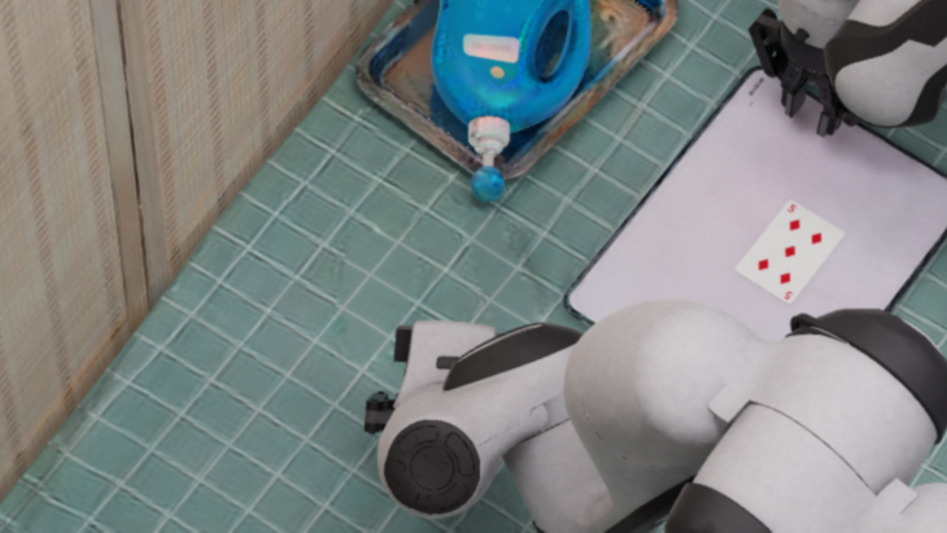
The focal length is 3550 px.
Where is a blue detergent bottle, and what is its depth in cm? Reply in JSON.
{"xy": [497, 82], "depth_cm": 299.4}
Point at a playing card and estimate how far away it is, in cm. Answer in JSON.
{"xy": [789, 272], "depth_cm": 297.3}
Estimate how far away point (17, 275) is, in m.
2.691
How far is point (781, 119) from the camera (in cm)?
305.8
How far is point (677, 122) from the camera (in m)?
3.056
